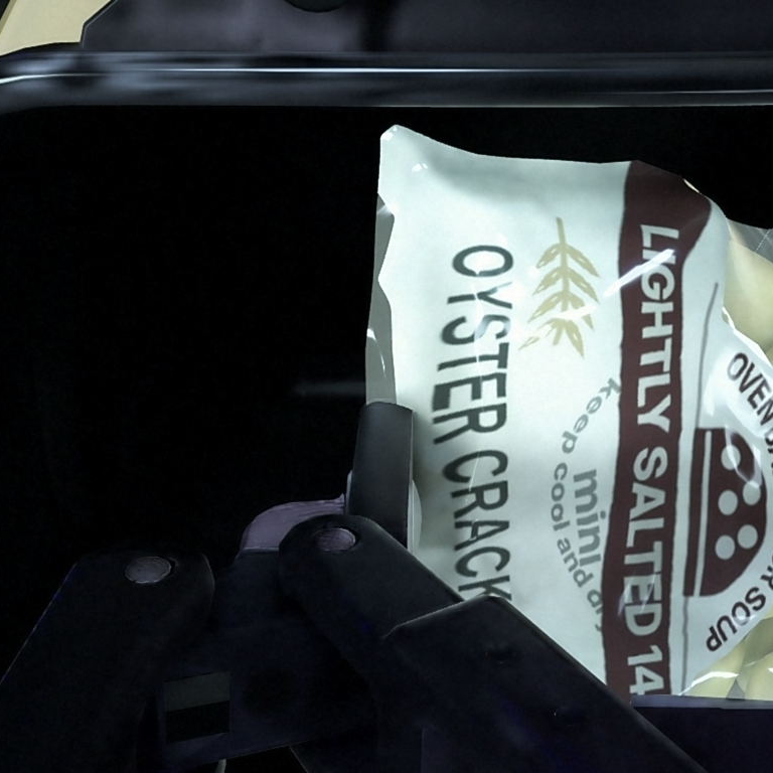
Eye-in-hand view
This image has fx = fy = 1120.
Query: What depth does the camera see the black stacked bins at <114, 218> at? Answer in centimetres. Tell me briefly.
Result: Depth: 21.8 cm.
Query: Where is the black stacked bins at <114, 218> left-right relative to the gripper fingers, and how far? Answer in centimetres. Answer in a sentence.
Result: I'd say 9.7 cm left.
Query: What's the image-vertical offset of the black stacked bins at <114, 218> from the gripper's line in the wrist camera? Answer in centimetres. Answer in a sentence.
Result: Nudge it 1.9 cm up.
